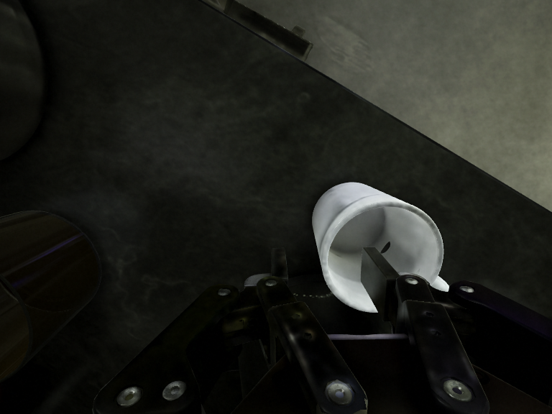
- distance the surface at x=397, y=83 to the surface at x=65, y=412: 1.17m.
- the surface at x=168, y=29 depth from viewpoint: 0.22m.
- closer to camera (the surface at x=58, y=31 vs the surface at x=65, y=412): The surface at x=58, y=31.
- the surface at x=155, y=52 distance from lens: 0.22m.
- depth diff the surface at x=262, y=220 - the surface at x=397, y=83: -0.77m.
